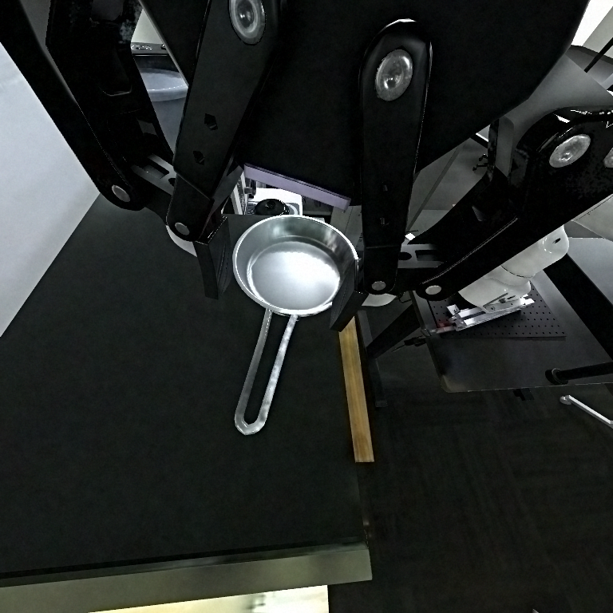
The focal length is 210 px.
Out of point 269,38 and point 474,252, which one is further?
point 474,252

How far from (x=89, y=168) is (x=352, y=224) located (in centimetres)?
149.3

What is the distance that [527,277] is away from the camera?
22.02 inches

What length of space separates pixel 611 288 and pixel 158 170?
128.1 cm

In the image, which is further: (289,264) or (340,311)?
(289,264)

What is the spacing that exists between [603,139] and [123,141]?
12.1cm

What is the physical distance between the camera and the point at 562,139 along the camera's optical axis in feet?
0.14

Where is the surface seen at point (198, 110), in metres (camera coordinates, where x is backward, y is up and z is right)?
(-0.044, 0.042, -0.023)

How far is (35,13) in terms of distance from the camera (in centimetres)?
4.0

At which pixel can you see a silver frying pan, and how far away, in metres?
[300,271], 0.226 metres

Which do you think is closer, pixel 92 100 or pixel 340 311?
pixel 92 100

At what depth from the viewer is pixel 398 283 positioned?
0.09 meters

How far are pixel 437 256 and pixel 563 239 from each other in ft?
2.26

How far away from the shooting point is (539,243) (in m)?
0.49

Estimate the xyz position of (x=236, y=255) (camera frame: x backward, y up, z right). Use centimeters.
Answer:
(-19.6, 4.7, -6.5)

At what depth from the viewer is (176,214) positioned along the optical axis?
0.229 ft

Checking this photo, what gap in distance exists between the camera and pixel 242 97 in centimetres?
4.2

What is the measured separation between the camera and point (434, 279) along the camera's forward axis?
0.242 ft
